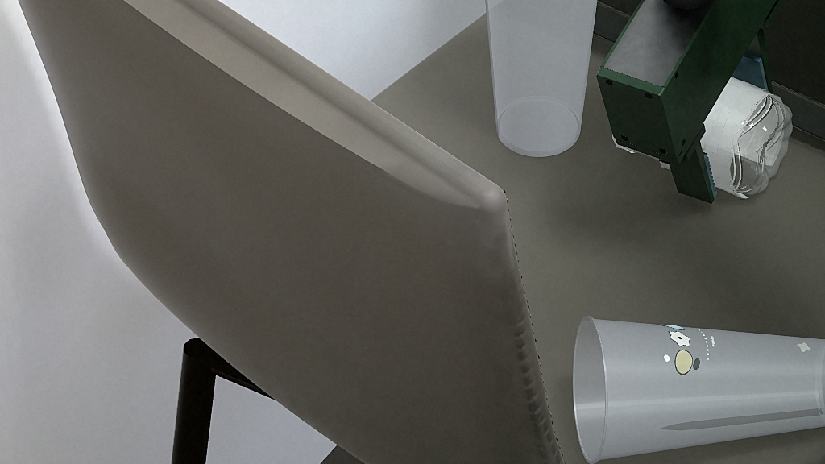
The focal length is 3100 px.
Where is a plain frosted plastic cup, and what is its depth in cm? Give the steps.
Position in the image: (526, 118)
Edge pixels: (492, 78), (587, 78)
Size in pixels = 587 - 492 = 95 px
Real size ≈ 5.9 cm
Distance = focal length × real size / size in pixels = 3100 × 5.9 / 95 = 192.5 cm
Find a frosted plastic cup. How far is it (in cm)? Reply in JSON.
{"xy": [623, 408], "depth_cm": 172.3}
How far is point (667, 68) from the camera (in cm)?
177.1
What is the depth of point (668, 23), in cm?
178.9
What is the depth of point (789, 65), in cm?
197.5
